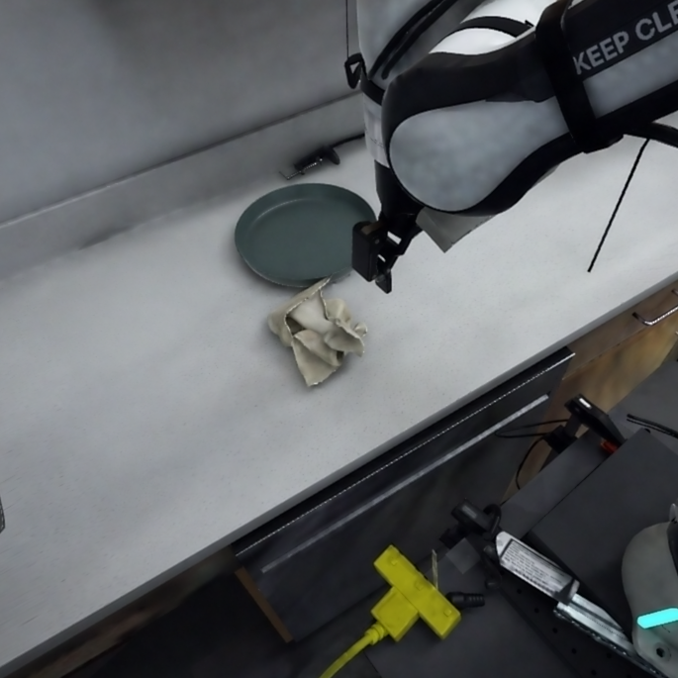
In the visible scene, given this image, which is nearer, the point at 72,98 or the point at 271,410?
the point at 271,410

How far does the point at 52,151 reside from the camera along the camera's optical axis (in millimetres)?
899

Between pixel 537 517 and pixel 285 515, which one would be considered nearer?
pixel 537 517

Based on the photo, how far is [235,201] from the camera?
1.086m

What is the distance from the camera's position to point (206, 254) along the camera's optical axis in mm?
998

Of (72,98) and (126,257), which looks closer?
(72,98)

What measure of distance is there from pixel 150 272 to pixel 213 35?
0.405 m

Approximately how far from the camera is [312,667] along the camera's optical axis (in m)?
1.353

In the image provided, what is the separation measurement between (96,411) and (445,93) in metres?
0.702

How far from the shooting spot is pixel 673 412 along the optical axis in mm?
778

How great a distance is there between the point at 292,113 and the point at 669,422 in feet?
2.738

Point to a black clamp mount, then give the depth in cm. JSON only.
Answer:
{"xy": [304, 164], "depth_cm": 113.2}

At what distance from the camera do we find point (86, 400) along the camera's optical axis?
82.3 cm

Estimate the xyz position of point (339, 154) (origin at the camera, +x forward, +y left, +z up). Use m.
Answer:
(1.159, -0.002, 0.384)

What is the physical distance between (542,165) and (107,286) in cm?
84.6

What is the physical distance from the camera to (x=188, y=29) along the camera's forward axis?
2.880 ft

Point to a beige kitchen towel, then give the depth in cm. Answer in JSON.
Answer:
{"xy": [330, 339], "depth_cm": 80.6}

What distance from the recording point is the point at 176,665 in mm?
1376

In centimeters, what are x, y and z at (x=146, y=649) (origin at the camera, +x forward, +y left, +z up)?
(140.1, 47.6, -77.1)
